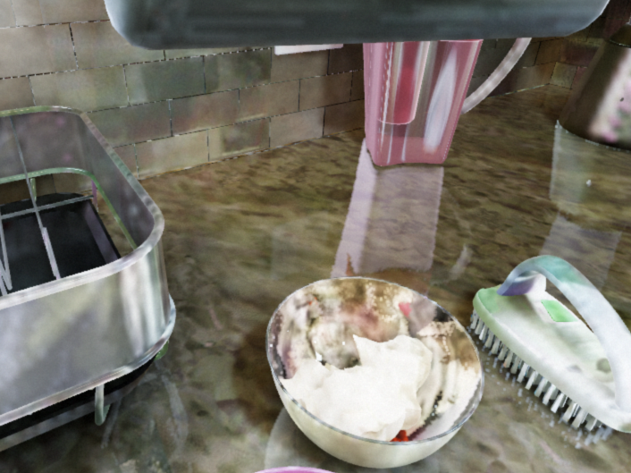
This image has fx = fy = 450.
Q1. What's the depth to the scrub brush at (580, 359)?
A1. Relative to the camera, the scrub brush at (580, 359) sits at a depth of 32.9 cm.

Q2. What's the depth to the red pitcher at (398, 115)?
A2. Relative to the camera, the red pitcher at (398, 115) sits at a depth of 58.2 cm.

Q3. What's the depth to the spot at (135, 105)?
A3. Relative to the camera, the spot at (135, 105) sits at a depth of 50.5 cm.

